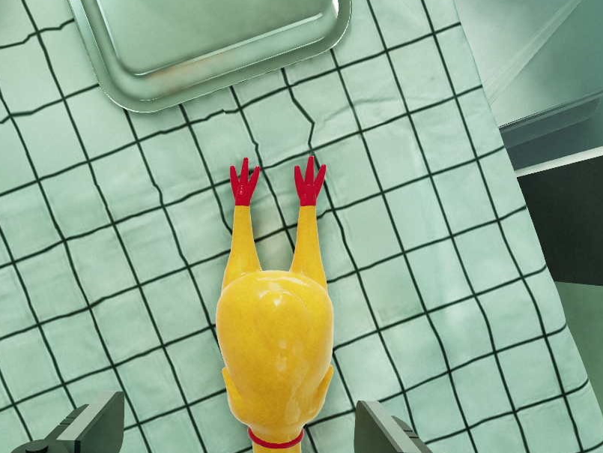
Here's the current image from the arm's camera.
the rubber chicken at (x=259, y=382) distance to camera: 21.0 cm
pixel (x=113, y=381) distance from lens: 24.7 cm
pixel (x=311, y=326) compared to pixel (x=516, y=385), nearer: pixel (x=311, y=326)
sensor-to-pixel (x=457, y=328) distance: 29.2 cm
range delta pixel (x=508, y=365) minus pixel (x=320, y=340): 7.8 cm
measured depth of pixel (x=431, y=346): 28.6 cm
